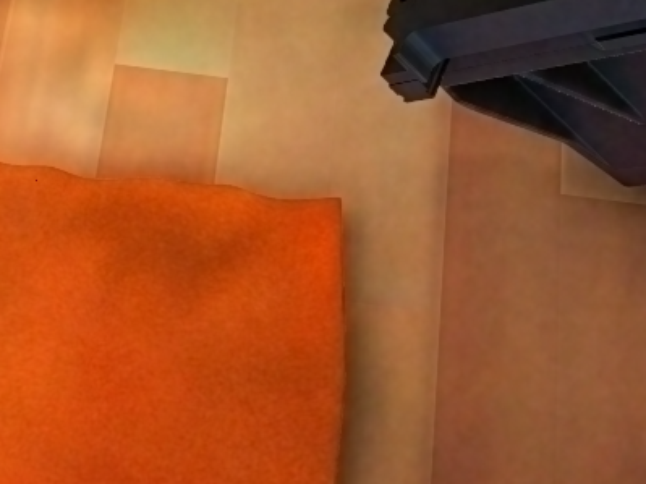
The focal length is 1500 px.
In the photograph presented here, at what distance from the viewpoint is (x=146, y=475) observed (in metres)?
0.349

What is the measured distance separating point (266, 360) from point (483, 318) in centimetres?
5.9

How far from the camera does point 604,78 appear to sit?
0.358 meters

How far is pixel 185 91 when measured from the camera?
1.318ft

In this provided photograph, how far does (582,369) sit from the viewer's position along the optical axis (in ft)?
1.257

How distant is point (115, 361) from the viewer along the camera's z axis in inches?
14.11

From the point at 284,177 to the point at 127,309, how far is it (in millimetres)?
59

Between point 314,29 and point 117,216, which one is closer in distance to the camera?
point 117,216

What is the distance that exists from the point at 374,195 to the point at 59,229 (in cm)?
8.4

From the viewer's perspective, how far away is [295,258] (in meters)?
0.376

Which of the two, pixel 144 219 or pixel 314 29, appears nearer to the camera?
pixel 144 219

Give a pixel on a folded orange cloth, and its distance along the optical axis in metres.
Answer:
[136,444], 0.352 metres

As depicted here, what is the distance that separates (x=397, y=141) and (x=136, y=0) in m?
0.082

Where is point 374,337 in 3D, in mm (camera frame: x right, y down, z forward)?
(13, 24, 380)

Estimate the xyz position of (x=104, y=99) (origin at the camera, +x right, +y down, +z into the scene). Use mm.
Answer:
(-59, -38, 398)

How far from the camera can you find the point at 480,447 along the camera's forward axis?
37.2cm

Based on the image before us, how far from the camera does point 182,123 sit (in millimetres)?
398
